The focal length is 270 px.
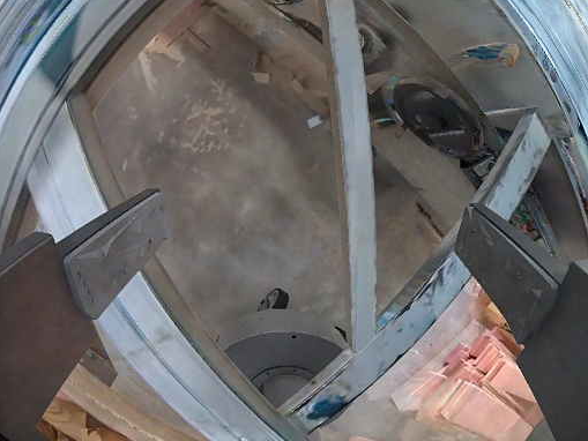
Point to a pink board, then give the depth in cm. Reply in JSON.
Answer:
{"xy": [486, 416], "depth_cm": 105.2}

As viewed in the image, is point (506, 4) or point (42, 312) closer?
point (42, 312)

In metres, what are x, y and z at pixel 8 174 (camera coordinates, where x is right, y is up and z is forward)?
(-0.240, 0.034, 0.138)

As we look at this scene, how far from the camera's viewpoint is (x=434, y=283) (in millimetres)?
267

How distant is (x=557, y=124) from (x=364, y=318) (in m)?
0.367

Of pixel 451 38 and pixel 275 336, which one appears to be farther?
pixel 275 336

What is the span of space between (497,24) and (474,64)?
0.295 feet

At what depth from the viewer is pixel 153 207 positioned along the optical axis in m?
0.068

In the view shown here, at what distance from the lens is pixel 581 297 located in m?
0.025

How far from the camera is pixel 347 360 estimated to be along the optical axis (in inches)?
10.92

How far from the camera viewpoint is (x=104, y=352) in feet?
2.288

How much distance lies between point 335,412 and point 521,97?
49.4 centimetres

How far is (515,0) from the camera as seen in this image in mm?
172

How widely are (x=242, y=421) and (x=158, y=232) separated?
26.1 cm

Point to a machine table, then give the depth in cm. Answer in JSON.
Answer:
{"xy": [537, 32], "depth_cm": 18.1}

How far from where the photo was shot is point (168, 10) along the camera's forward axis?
0.660 ft

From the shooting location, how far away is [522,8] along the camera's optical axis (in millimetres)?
175

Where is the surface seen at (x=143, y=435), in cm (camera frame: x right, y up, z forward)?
(-19.0, -26.6, 23.0)

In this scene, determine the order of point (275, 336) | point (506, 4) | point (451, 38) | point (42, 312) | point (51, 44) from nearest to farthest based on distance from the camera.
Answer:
point (42, 312) < point (51, 44) < point (506, 4) < point (451, 38) < point (275, 336)
